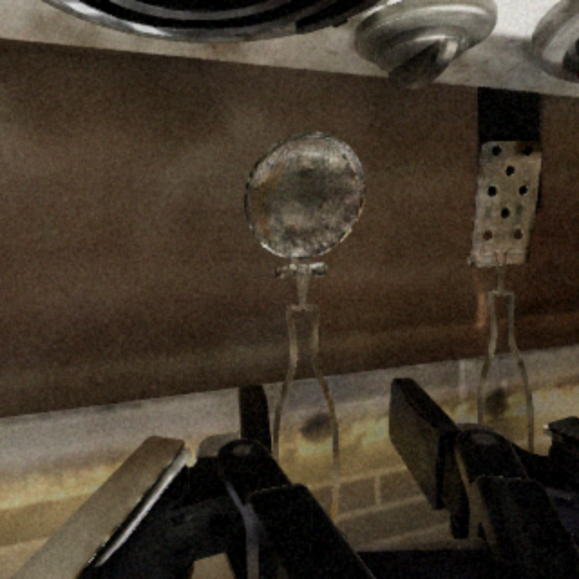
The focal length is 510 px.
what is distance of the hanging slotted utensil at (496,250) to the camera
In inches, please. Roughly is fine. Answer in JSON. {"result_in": 9}
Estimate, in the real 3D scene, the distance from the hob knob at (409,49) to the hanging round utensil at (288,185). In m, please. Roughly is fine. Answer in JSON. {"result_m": 0.08}
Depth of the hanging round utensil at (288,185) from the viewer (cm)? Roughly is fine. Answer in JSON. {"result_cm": 18}
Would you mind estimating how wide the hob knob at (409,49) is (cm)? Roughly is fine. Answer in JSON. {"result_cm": 2}
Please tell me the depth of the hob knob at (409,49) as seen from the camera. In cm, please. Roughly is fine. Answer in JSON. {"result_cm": 20}
